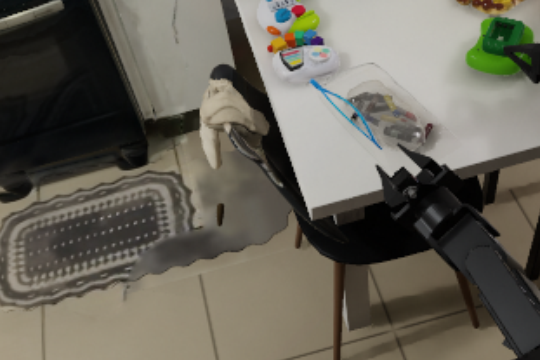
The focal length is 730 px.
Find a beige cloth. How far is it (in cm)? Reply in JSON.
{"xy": [221, 110], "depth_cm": 126.7}
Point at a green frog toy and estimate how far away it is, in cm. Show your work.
Position in the image: (490, 60)
Edge pixels: (488, 72), (514, 19)
Apparent size = sqrt((514 - 488)^2 + (72 - 19)^2) = 59 px
Actual size ≈ 10.7 cm
Depth = focal length * actual size / apparent size = 730 * 10.7 / 59 = 132.4 cm
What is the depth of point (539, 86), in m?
1.226
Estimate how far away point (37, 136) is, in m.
2.193
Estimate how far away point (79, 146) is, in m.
2.247
